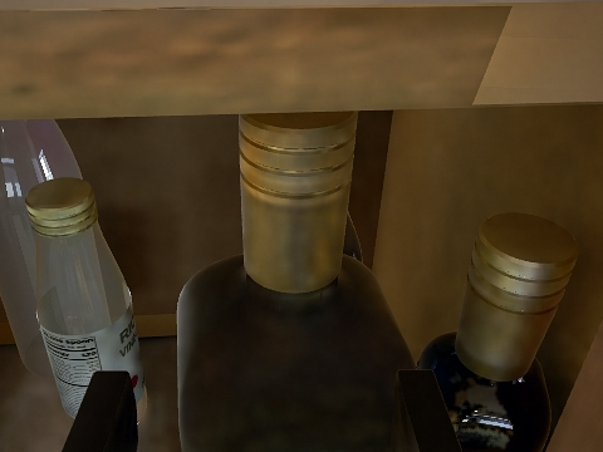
Is pixel column 23, row 391 nearer the camera than pixel column 259, row 62, or is it the reverse? Return JSON.
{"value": "pixel column 259, row 62"}
Is the gap between the camera and pixel column 520, row 266 smaller than 40 cm? Return JSON.
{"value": true}
Along the viewing direction, how far away is pixel column 508, row 226? Report lengths in centimeters. Return JSON.
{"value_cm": 18.4}
How far away does pixel column 589, row 273 sit from the point where this was shot? Report lengths in centimeters. Return JSON.
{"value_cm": 19.5}
Which is further into the scene, pixel column 94, row 348 or pixel column 544, row 107? Return JSON.
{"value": "pixel column 94, row 348"}
Pixel column 544, row 107 to pixel column 23, row 391, how far? Report lengths in centimeters. Return JSON.
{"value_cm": 37.7}
